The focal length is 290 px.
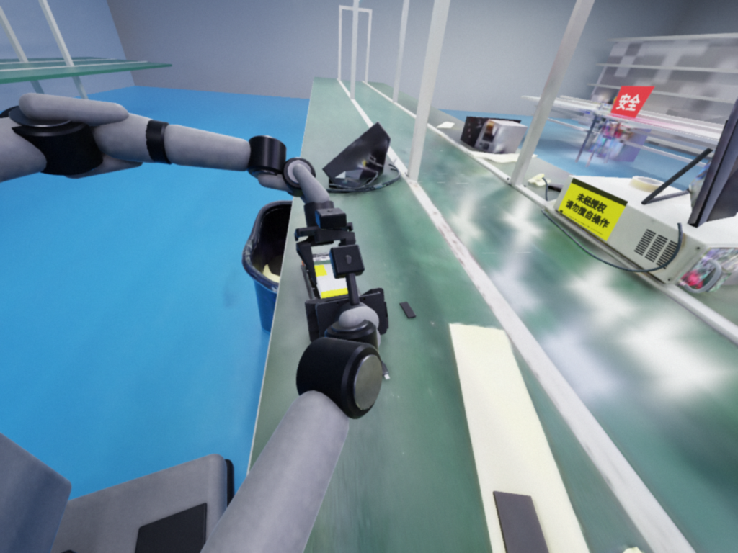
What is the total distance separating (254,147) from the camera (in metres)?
0.490

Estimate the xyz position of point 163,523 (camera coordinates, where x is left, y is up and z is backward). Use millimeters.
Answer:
(511, -616, -728)

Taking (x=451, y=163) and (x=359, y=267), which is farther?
(x=451, y=163)

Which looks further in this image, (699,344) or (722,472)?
(699,344)

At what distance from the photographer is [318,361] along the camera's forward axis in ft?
0.827

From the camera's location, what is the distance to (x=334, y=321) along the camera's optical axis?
42.1 cm

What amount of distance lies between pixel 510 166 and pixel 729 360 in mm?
1124

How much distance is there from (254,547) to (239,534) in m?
0.012

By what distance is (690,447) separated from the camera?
0.387m

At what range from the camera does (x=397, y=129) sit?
77.48 inches

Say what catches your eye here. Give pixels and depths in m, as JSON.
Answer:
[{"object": "monitor", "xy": [706, 189], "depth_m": 0.617}, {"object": "cream paper sheet", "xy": [517, 498], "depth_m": 0.311}, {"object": "white equipment box", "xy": [623, 232], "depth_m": 0.763}]

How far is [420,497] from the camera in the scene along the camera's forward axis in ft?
1.018

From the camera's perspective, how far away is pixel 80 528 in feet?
2.340

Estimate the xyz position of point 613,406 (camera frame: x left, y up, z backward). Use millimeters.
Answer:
(-358, -190, -427)

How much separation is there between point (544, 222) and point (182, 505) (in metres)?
1.319

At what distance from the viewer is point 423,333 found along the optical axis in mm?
497

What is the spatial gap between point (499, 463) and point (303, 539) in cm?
25.1

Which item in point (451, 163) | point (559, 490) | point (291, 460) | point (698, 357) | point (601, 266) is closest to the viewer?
point (291, 460)
